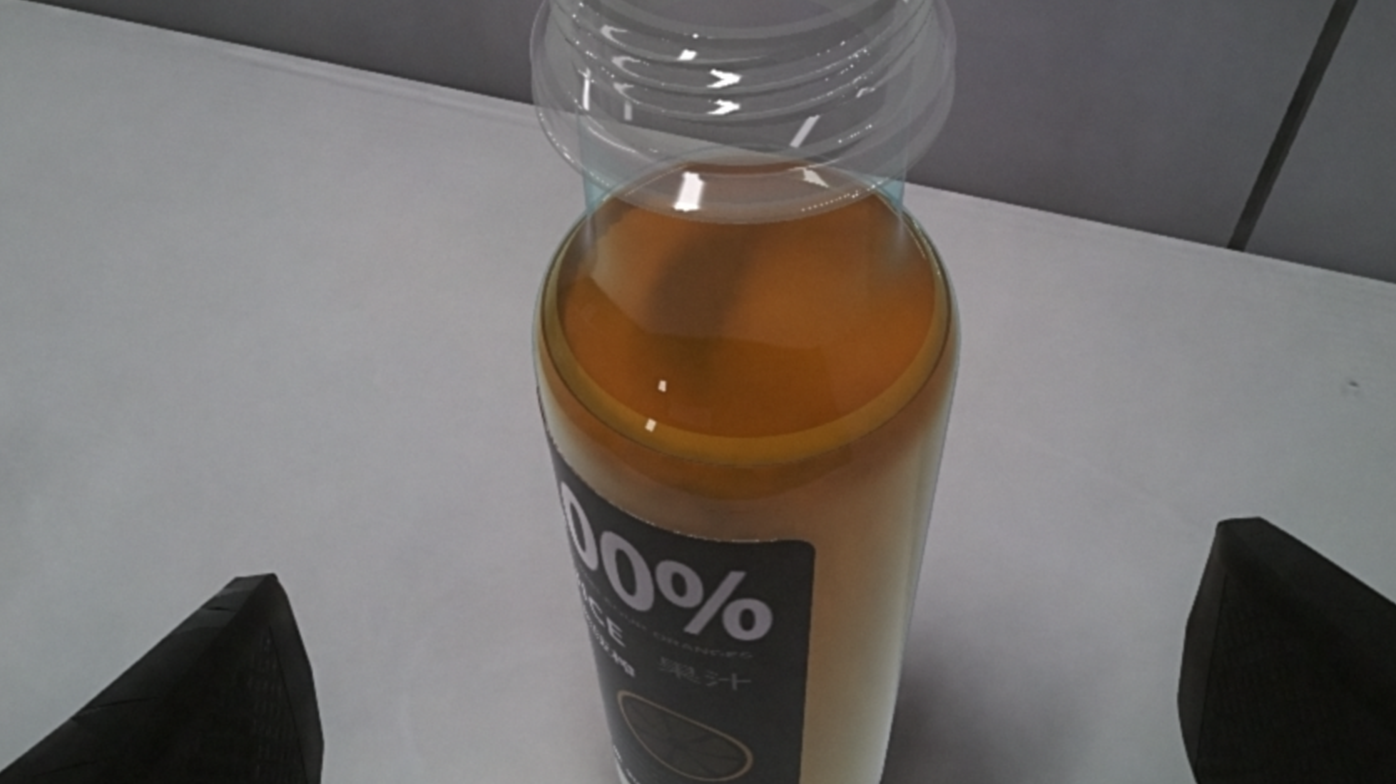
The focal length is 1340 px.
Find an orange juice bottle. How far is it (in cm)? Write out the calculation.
Location: (744, 622)
Endpoints: (535, 377), (957, 374)
Apparent size = sqrt((957 - 535)^2 + (377 - 374)^2) = 422 px
Real size: about 4.9 cm
Depth = focal length * real size / apparent size = 1340 * 4.9 / 422 = 15.6 cm
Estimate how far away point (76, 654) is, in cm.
28.2
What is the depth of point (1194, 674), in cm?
11.8
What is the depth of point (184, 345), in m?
0.333
